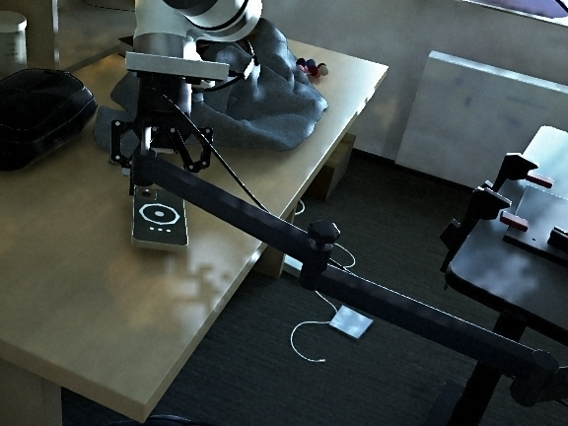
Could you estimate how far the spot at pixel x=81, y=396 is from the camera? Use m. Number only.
1.43
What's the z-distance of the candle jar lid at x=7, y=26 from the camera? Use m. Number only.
1.07
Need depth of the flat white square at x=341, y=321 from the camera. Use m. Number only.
1.81
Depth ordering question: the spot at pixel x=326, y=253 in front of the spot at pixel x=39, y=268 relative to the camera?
yes
